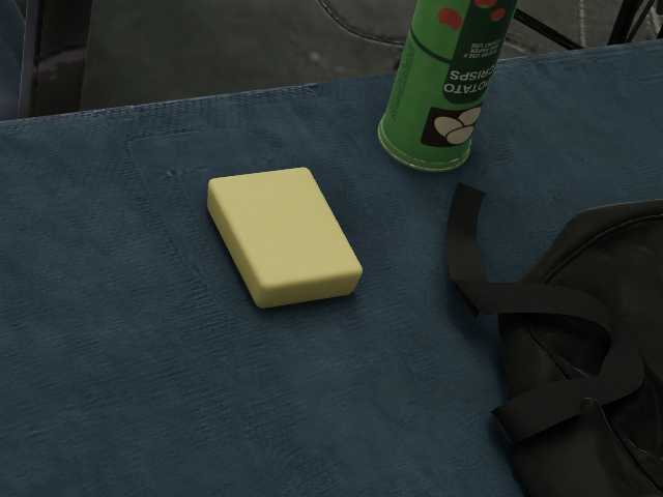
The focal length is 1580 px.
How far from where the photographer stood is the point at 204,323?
3.312ft

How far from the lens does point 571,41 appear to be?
2476 mm

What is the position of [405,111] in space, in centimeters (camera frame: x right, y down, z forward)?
(5.3, -9.9, 113.5)

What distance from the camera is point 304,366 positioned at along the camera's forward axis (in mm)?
1001

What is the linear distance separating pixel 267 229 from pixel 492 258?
16.8cm

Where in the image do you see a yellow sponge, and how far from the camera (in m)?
(284,242), 1.038 m

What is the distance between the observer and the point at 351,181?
113.4 centimetres

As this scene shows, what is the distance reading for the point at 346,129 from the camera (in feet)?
3.853

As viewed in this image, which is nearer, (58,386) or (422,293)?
(58,386)

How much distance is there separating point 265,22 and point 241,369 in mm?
1622

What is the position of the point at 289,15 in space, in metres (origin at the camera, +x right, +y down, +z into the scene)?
(-0.068, -0.381, 2.576)

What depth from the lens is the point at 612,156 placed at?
1215 mm

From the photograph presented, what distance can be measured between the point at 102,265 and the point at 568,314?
0.303 metres

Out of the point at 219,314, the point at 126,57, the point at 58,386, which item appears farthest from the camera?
the point at 126,57

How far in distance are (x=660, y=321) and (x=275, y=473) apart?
0.287 metres

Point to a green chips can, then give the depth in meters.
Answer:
[427,116], 1.126 meters

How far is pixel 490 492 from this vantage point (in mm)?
959

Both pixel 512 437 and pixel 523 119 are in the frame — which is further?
pixel 523 119

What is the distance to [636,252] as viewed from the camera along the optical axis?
3.571 feet
